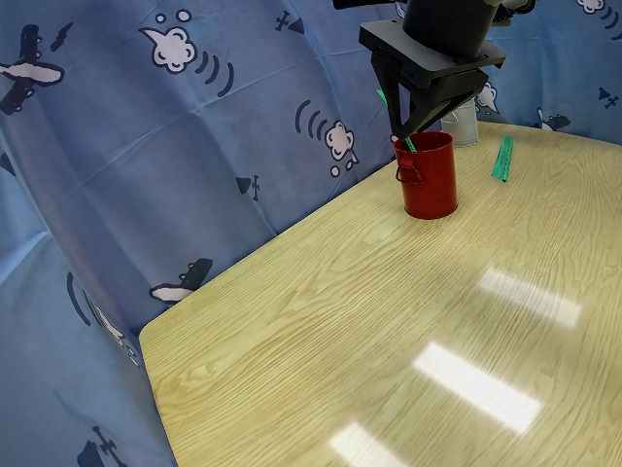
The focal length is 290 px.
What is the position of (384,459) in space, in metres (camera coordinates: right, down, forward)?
(0.061, 0.188, 0.188)

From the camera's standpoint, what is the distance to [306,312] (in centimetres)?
36.3

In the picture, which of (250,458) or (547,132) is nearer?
(250,458)

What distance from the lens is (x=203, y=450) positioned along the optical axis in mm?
230

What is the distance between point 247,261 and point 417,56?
1.413 feet

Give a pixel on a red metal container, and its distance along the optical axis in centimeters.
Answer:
[430, 169], 39.3 centimeters

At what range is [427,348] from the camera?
26.6cm

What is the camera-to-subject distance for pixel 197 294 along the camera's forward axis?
1.528 feet

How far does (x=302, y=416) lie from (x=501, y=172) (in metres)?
0.532

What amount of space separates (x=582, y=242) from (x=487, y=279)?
0.557ft

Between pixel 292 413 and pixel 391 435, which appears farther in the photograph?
pixel 292 413

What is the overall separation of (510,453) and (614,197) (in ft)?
1.544

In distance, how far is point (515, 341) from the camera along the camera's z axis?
0.230 meters

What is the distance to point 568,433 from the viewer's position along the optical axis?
13.4cm

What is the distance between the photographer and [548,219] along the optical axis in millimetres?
342

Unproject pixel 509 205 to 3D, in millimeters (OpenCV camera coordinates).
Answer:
(324, -45, 401)

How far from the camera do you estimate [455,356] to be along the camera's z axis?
0.247 metres

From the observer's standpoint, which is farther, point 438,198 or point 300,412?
point 438,198
